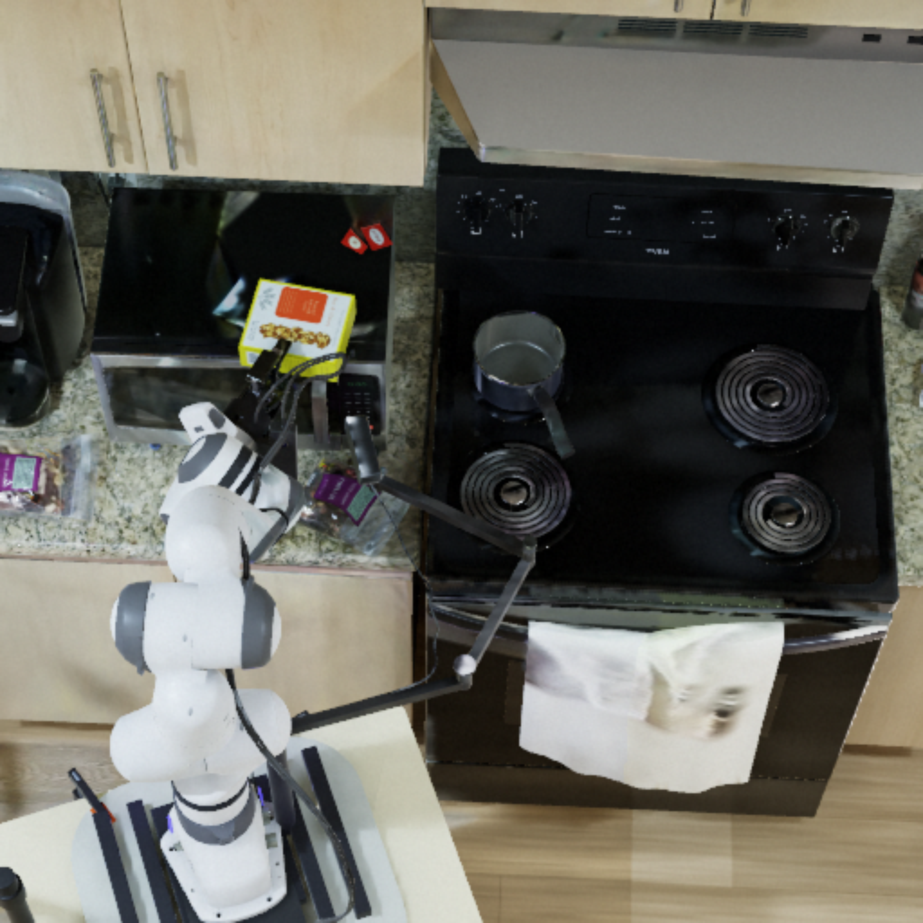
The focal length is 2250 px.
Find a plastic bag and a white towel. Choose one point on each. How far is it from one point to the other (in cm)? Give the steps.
Plastic bag: at (42, 476), depth ~ 367.3 cm
White towel: at (680, 740), depth ~ 378.5 cm
Gap in the image plane ~ 114.4 cm
Depth gap = 378.5 - 367.3 = 11.2 cm
Total distance = sqrt(gap in the image plane**2 + depth gap**2) = sqrt(114.4**2 + 11.2**2) = 114.9 cm
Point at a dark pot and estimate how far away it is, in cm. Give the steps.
Position in the image: (521, 375)
Edges: (477, 388), (560, 382)
Apparent size = sqrt((560 - 477)**2 + (388 - 382)**2) = 83 px
Physical size ~ 13.7 cm
Depth = focal length * physical size / apparent size = 2250 * 13.7 / 83 = 371.4 cm
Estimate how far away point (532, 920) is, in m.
4.245
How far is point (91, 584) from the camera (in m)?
3.822
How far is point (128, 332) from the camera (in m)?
3.526
